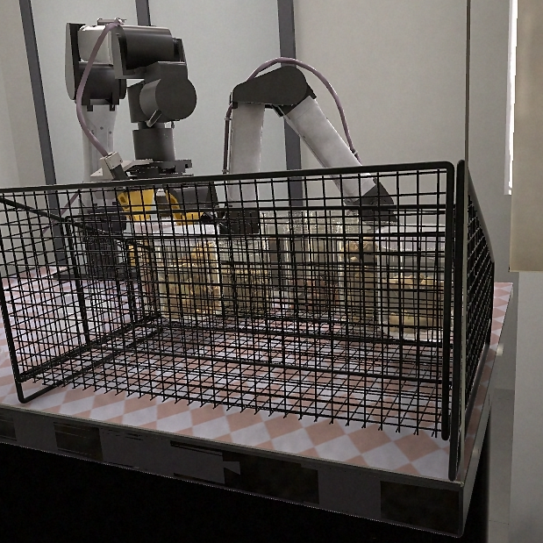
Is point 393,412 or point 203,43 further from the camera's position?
point 203,43

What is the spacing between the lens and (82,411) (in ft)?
1.791

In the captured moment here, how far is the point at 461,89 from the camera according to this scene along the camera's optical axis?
217.8 centimetres

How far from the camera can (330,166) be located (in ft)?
3.286

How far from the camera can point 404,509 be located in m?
0.437

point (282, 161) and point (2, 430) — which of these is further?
point (282, 161)

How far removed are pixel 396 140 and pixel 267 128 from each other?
568 mm

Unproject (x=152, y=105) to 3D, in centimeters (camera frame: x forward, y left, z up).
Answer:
(72.4, 15.2, 21.0)

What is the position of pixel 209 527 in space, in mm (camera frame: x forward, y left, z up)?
(499, 55, -225)

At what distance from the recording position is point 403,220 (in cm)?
237.5

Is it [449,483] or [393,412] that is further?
[393,412]

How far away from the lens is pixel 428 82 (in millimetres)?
2219

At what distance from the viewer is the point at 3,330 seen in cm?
83.1

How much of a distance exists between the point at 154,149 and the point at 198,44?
1964 mm

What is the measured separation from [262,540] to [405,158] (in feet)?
6.685

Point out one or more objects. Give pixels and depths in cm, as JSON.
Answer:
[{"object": "black wire rack", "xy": [453, 423], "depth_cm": 38.3}]

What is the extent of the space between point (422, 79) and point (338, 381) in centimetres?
192.8

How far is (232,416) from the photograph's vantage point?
51.8 cm
